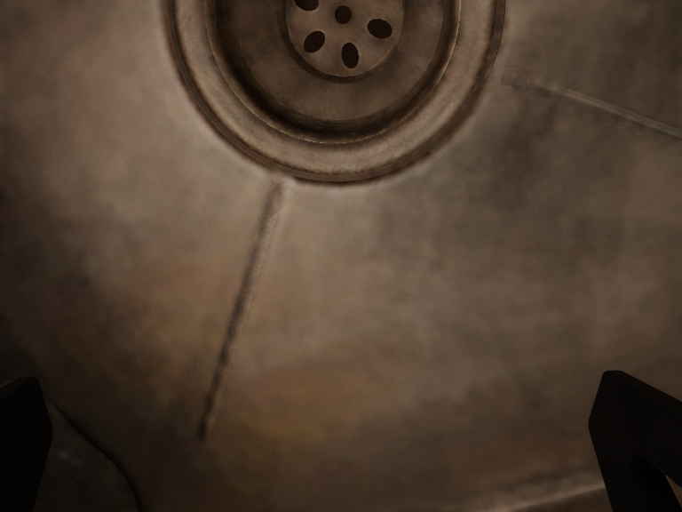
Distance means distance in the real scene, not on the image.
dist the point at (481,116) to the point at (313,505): 7 inches
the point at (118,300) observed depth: 10 inches
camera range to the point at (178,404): 10 inches
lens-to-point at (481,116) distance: 8 inches
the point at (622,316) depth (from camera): 8 inches
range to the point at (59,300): 10 inches
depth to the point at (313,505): 11 inches
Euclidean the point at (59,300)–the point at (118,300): 1 inch
